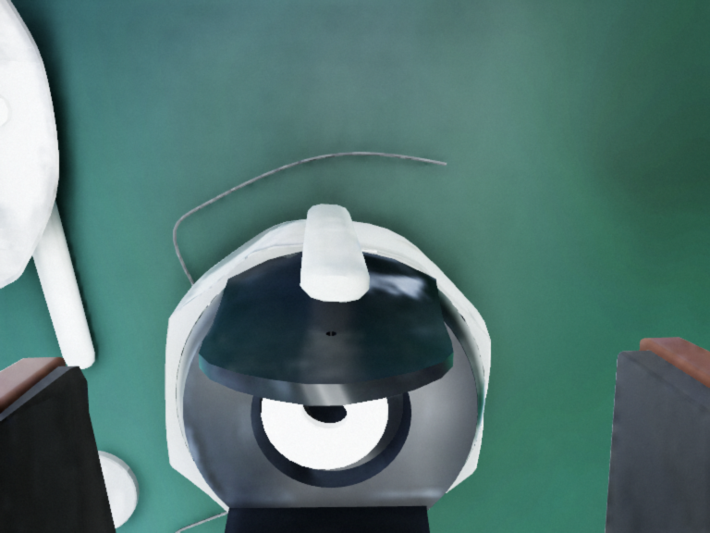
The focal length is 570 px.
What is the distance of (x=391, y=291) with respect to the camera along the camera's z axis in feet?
0.595

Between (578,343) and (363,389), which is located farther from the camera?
(578,343)

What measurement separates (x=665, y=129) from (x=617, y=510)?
0.772 feet

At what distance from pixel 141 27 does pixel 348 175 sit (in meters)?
0.105

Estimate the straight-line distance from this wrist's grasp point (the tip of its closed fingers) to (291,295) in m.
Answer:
0.117

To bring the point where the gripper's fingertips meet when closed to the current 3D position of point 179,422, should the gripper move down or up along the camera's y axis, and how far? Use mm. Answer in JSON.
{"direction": "down", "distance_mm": 35}

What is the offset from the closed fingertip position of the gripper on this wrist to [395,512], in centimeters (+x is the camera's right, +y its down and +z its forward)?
(1.4, 6.5, 14.0)

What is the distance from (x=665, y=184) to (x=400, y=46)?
0.133m

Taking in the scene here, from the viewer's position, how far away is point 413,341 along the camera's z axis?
0.500ft

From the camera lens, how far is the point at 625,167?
25.3 centimetres

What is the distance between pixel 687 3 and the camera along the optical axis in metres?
0.240

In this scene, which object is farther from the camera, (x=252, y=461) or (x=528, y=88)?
(x=528, y=88)

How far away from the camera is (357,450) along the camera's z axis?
19.5cm

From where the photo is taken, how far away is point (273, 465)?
20.0 centimetres

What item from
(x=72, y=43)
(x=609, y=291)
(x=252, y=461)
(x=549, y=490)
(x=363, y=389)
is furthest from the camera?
(x=549, y=490)

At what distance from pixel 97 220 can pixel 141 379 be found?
3.02 inches

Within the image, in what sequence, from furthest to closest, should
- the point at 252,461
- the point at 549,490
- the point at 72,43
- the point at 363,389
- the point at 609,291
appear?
the point at 549,490, the point at 609,291, the point at 72,43, the point at 252,461, the point at 363,389

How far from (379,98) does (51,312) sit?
0.173 meters

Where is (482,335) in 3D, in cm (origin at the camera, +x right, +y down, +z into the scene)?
(4.6, 2.5, 20.5)

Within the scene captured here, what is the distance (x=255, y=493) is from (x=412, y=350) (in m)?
0.096

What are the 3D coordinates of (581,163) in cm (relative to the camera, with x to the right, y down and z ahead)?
(10.0, -4.6, 25.3)

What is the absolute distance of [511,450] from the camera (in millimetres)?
281

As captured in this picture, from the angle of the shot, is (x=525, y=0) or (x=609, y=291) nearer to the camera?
(x=525, y=0)

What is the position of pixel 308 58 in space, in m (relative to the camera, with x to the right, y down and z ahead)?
(-0.020, -0.088, 0.240)

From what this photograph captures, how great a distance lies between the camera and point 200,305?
0.199 m

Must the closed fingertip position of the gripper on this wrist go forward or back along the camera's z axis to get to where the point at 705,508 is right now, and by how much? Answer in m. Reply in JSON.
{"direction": "back", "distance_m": 0.016}

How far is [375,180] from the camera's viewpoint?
25.2cm
